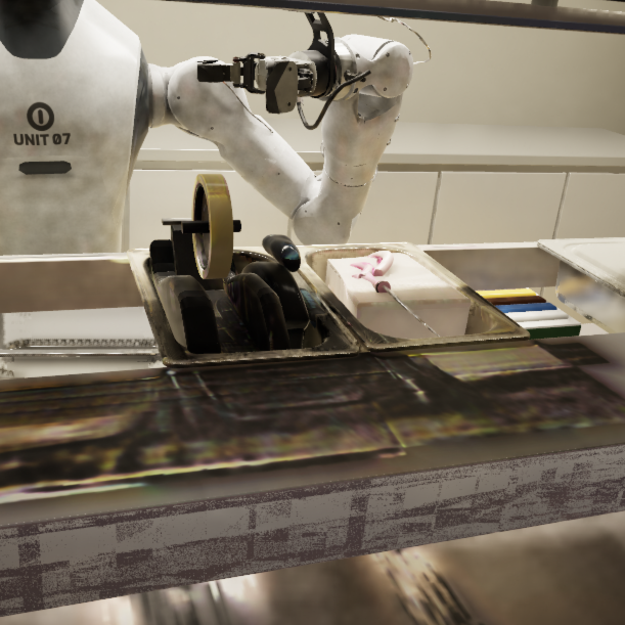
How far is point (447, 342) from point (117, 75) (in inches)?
26.64

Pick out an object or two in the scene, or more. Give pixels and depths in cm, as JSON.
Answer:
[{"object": "lidded pan", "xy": [595, 296], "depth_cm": 91.6}, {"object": "pan lid", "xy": [621, 274], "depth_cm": 89.4}, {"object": "steel pan", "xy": [173, 354], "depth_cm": 62.5}]

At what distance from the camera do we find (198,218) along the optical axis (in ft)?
2.537

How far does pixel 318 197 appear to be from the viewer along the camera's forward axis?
49.68 inches

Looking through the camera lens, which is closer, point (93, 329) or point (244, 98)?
point (93, 329)

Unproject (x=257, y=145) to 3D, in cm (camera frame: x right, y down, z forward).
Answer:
(-8.8, -26.5, 123.9)

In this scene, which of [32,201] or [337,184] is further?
[337,184]

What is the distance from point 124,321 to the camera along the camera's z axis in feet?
3.504

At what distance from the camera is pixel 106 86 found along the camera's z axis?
42.88 inches

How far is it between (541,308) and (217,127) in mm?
560

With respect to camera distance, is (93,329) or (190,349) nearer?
(190,349)

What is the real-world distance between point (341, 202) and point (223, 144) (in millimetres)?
207

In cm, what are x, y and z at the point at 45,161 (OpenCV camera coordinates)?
(-37.3, -21.1, 108.8)

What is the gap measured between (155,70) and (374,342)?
700mm

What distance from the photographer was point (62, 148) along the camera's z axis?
1073 mm

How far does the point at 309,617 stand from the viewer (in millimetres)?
707

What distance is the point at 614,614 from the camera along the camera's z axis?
0.744 meters

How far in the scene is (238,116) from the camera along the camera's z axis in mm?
1211
